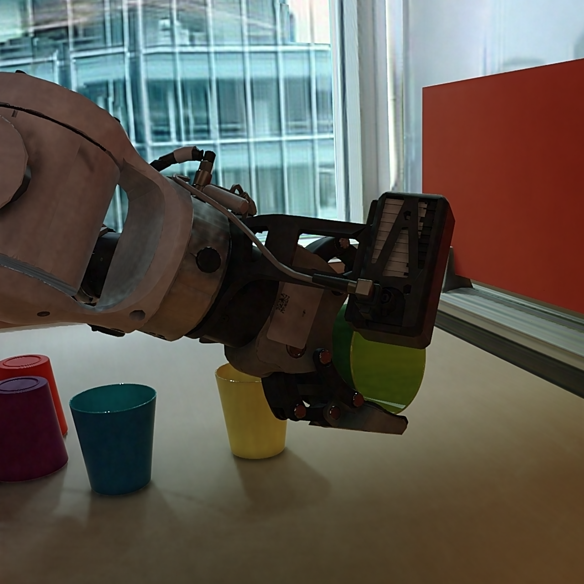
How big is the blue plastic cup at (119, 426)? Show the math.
True size ≈ 10.2 cm
Opposite edges: (109, 384), (135, 491)
Size in pixels = √((135 - 109)² + (491 - 384)²) = 110 px
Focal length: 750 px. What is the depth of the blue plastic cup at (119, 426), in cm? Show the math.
Distance from the camera = focal length × true size / size in pixels = 750 × 10.2 / 110 = 69.5 cm
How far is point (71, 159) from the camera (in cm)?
32.9
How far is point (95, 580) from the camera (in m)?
0.52
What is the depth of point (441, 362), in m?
0.98
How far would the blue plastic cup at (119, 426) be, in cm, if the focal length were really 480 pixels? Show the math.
Distance from the camera = focal length × true size / size in pixels = 480 × 10.2 / 110 = 44.5 cm
